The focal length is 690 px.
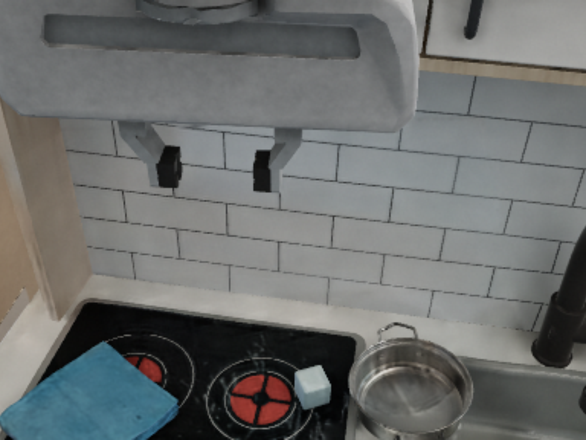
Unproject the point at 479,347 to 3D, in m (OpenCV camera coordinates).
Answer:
(0.175, 0.119, 0.645)

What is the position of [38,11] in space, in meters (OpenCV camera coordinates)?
(-0.111, -0.091, 0.306)

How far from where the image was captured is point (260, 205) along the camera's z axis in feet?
2.060

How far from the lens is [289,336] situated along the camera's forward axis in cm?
64.5

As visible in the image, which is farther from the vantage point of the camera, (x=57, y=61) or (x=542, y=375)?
(x=542, y=375)

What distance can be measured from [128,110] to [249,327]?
0.356 meters

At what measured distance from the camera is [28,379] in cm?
60.4

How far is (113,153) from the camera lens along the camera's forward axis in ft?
2.036

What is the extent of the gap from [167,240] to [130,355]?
11.4 centimetres

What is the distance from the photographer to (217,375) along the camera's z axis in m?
0.607

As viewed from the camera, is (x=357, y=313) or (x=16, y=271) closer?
(x=357, y=313)

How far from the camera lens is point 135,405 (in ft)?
1.863

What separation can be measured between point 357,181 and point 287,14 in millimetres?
313

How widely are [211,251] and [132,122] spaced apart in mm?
331

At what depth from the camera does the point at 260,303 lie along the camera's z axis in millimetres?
686

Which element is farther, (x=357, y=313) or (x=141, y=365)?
(x=357, y=313)

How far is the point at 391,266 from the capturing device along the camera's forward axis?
0.645 metres

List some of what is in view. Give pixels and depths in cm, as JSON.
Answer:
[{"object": "silver metal pot", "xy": [421, 387], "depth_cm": 59.7}, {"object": "pale blue cube", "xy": [310, 382], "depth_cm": 57.1}]
